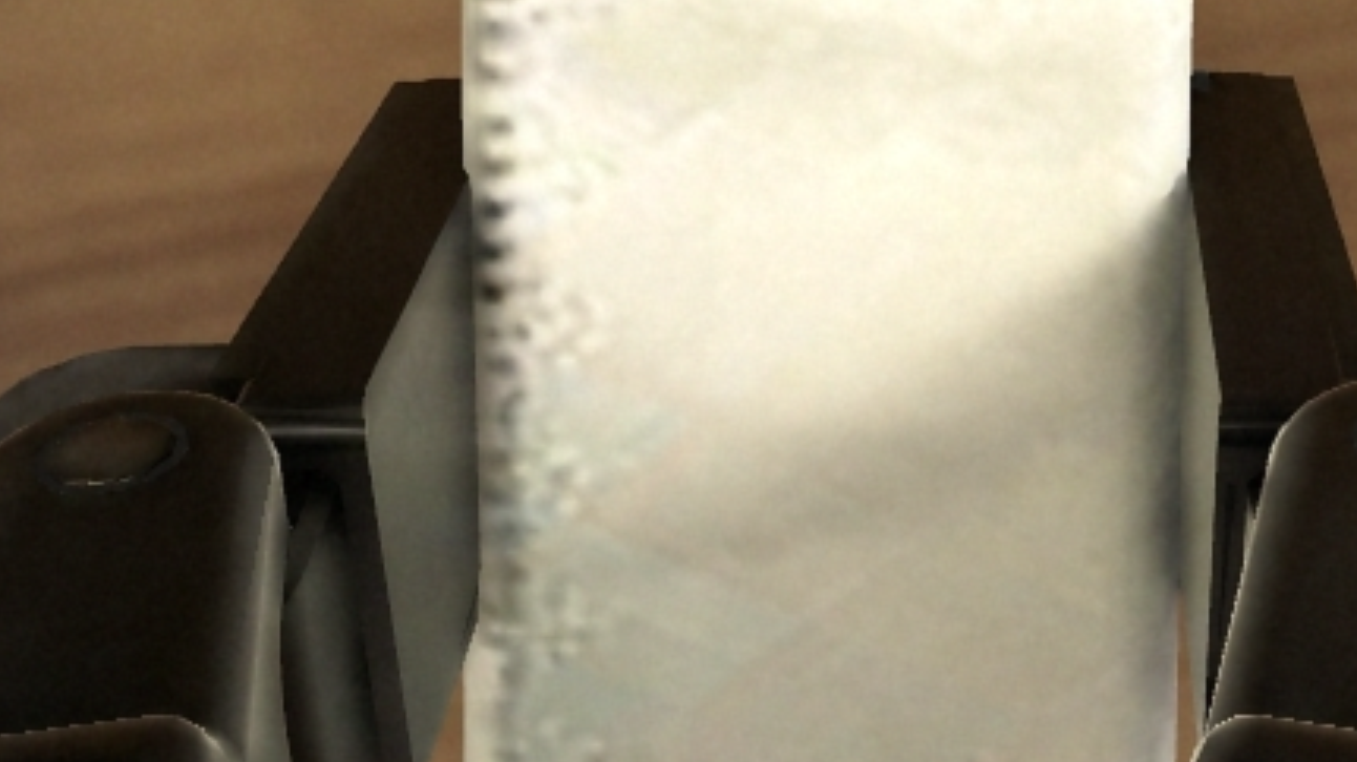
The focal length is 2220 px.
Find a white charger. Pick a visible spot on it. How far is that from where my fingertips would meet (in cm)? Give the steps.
Where the fingertips would meet: pixel (848, 214), depth ≈ 13.3 cm
White charger: pixel (817, 540), depth ≈ 11.3 cm
Forward = object depth - fingertip depth = 11.3 - 13.3 = -2.0 cm
Right of the fingertips ≈ 0.0 cm
Down from the fingertips ≈ 1.5 cm
Distance = √(forward² + right² + down²) = √((-2.0)² + 0.0² + 1.5²) = 2.5 cm
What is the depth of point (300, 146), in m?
0.19
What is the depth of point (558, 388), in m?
0.11
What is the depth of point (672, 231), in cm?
11.2
